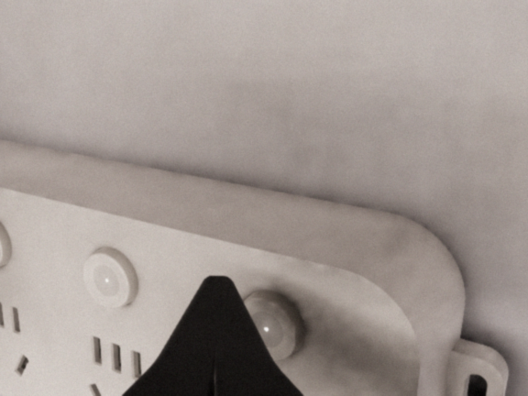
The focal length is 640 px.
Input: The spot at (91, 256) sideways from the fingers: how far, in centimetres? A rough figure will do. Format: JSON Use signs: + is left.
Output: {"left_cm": 3}
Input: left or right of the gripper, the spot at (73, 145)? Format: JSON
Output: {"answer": "left"}
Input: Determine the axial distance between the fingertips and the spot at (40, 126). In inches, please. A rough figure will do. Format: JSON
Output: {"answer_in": 3}
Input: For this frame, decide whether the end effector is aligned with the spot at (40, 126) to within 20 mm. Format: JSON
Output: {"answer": false}
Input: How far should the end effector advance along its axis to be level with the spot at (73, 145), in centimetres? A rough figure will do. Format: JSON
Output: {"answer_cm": 8}
